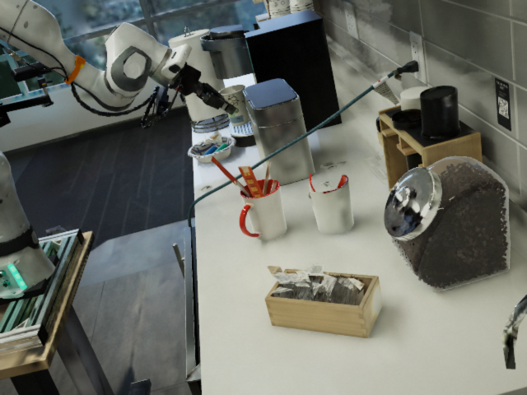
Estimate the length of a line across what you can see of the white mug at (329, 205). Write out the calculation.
Real size: about 8.2 cm
Opposite edges: (313, 208), (351, 202)
Size in the image = sqrt((351 - 313)^2 + (208 - 202)^2) = 38 px
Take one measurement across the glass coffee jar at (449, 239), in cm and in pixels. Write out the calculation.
Real size: about 22.6 cm
Opposite edges: (447, 157), (451, 287)
Size in the image = sqrt((451 - 447)^2 + (287 - 157)^2) = 130 px
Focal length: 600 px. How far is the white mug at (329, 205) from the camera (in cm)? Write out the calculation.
Distance = focal length * real size / size in the image = 600 * 8.2 / 38 = 129.5 cm
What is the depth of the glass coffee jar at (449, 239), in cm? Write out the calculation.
Distance = focal length * real size / size in the image = 600 * 22.6 / 130 = 104.3 cm
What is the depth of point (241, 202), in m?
1.52
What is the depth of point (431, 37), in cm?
127.0
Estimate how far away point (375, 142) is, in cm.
166.6
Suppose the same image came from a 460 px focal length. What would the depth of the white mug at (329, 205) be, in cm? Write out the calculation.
Distance = focal length * real size / size in the image = 460 * 8.2 / 38 = 99.3 cm
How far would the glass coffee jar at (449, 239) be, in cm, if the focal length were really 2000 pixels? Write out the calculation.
Distance = focal length * real size / size in the image = 2000 * 22.6 / 130 = 347.7 cm
